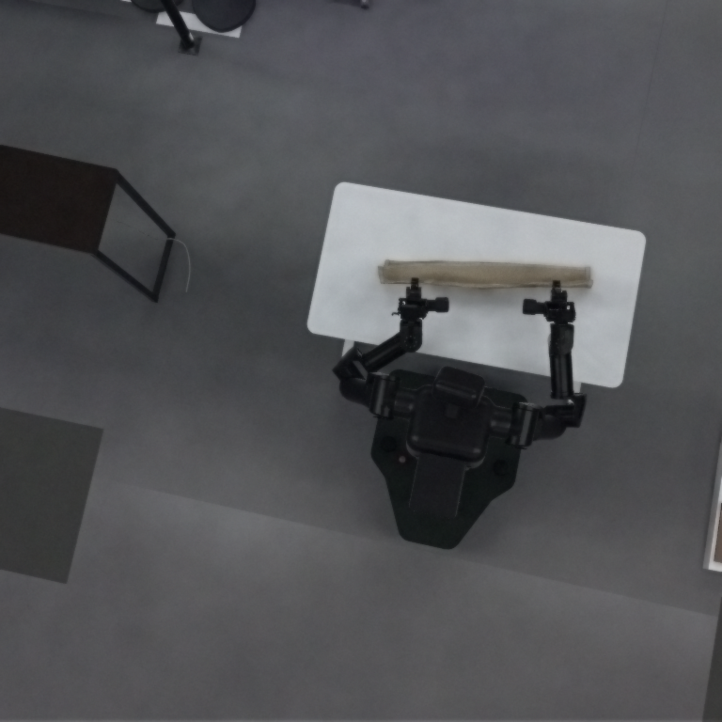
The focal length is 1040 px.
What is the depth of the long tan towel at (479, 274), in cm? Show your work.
Real size ~ 79.2 cm
Edges: (378, 272), (590, 278)
Size in the image = sqrt((590 - 378)**2 + (278 - 272)**2) = 212 px
Distance = focal length * real size / size in the image = 1040 * 79.2 / 212 = 388.5 cm
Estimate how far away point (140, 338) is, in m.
4.807
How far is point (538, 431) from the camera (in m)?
3.355
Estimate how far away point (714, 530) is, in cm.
439.9
